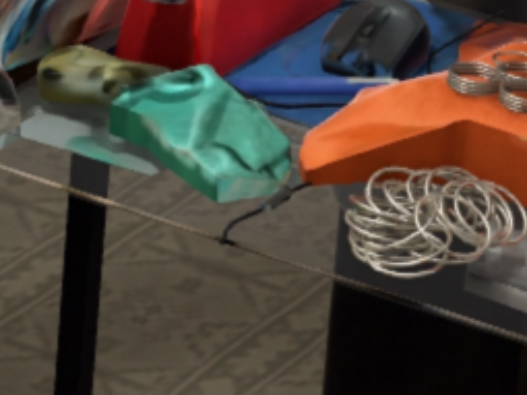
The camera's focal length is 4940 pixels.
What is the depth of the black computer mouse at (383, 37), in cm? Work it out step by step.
True span ~ 7.5 cm
Edges: (324, 35), (429, 39)
Apparent span = sqrt((429 - 324)**2 + (39 - 35)**2) = 105 px
Depth = focal length * true span / apparent span = 4940 * 7.5 / 105 = 352.9 cm
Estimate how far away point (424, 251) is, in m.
3.17
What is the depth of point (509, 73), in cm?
332.9
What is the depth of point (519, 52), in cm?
335.8
